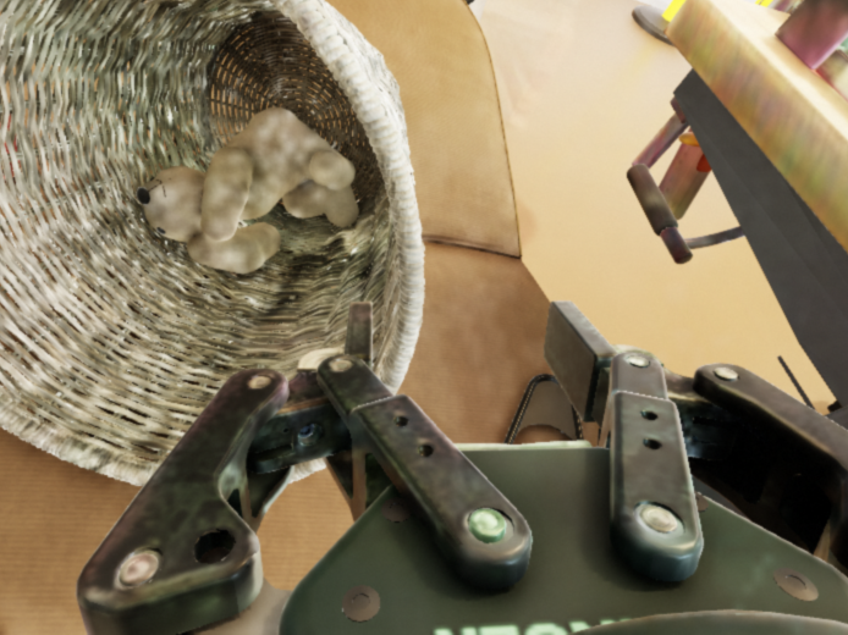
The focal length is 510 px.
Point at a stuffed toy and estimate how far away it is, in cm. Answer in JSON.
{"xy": [180, 193], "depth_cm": 35.6}
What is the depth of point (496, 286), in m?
0.489
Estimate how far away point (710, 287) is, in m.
1.382
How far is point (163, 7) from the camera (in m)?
0.328
